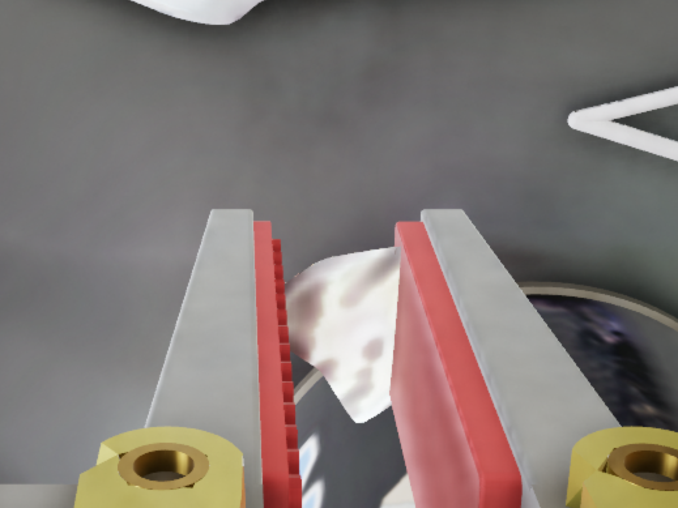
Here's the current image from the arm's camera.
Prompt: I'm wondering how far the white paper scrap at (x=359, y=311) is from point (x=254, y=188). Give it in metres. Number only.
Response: 0.078

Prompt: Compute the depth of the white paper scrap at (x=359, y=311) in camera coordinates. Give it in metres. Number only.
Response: 0.147

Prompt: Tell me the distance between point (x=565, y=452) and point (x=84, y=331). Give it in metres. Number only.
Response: 0.146

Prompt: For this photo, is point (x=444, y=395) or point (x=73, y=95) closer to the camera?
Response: point (x=444, y=395)

